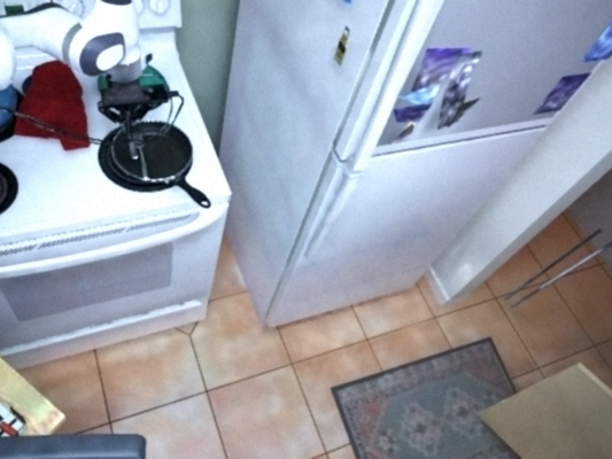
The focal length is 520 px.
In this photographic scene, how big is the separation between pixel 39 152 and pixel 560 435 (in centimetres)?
186.1

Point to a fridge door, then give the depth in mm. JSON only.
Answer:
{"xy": [400, 220], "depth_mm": 1667}

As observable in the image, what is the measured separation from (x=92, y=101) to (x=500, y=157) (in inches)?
46.57

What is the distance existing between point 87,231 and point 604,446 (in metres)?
1.70

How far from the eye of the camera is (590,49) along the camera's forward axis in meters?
1.26

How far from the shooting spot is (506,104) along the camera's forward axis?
132.2 centimetres

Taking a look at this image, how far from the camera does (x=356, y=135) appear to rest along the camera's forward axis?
1182mm

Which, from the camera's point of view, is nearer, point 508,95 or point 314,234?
point 508,95

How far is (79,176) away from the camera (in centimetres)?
130.1

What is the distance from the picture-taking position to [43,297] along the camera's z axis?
4.803 feet

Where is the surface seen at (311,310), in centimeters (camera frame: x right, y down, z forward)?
(2.2, 32.0, 206.7)

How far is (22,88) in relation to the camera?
137.9 cm

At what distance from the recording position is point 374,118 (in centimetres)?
110.3

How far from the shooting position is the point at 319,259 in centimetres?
168.3

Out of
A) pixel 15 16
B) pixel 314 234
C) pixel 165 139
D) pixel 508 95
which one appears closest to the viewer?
pixel 15 16

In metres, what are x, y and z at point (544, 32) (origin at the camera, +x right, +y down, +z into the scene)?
(0.506, -0.418, 1.132)

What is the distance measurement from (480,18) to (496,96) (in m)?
0.30

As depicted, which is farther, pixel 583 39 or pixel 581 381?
pixel 581 381
